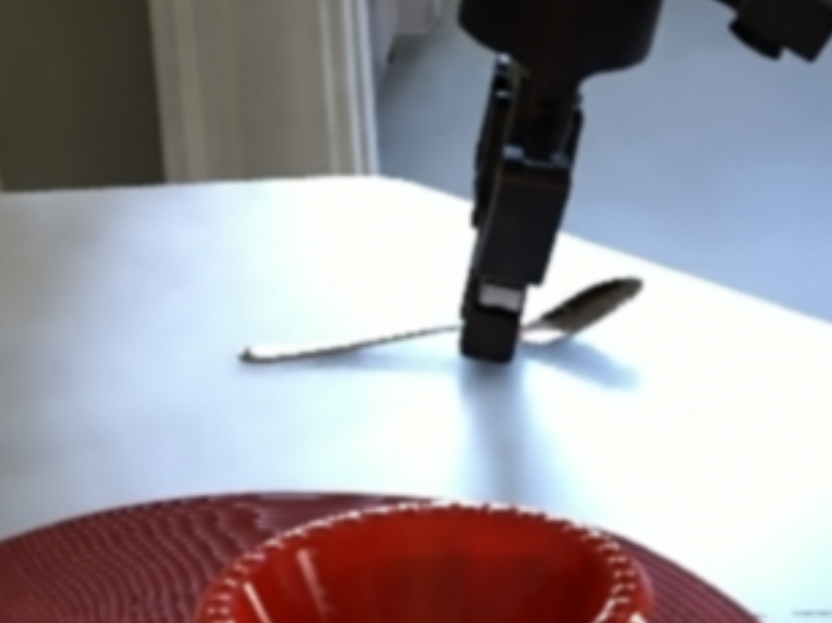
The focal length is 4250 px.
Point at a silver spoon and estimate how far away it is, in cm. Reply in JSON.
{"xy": [581, 318], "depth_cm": 170.4}
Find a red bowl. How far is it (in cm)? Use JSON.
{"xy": [386, 589], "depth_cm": 144.5}
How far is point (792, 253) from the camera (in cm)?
364.5
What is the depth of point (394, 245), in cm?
180.8
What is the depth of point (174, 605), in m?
1.511
